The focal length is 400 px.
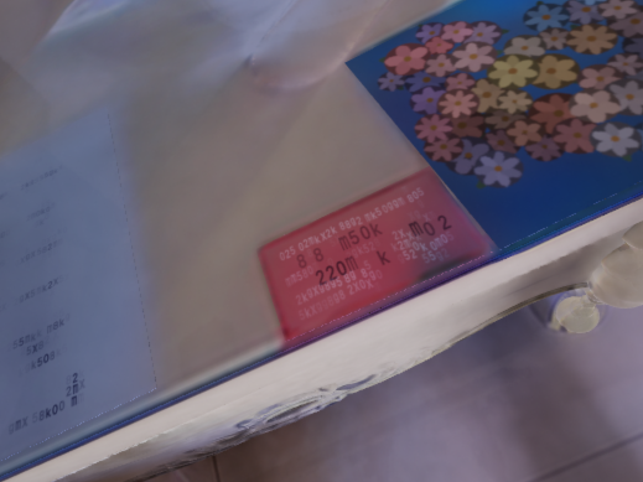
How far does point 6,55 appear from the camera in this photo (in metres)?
0.341

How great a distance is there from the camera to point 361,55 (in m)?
0.235

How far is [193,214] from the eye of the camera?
210mm

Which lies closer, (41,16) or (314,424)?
(41,16)

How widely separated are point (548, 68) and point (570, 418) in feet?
1.648

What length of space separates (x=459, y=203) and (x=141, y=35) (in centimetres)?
27.5

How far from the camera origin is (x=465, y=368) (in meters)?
0.578

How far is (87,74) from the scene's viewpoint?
297 millimetres

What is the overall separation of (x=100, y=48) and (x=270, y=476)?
0.565 metres

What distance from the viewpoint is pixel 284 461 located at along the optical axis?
579mm

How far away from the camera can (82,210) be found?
9.11 inches

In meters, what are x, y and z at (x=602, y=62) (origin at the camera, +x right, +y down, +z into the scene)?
(0.136, -0.086, 0.192)

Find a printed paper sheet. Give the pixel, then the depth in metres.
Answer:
[53,310], 0.203 metres

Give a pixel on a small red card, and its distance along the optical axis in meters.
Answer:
(390, 258), 0.172 meters

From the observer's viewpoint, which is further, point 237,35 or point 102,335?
point 237,35

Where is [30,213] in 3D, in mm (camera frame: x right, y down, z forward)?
(-176, -16, 241)

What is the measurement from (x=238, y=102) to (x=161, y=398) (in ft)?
0.555

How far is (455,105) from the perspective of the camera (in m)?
0.201

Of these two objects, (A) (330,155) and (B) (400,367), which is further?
(B) (400,367)
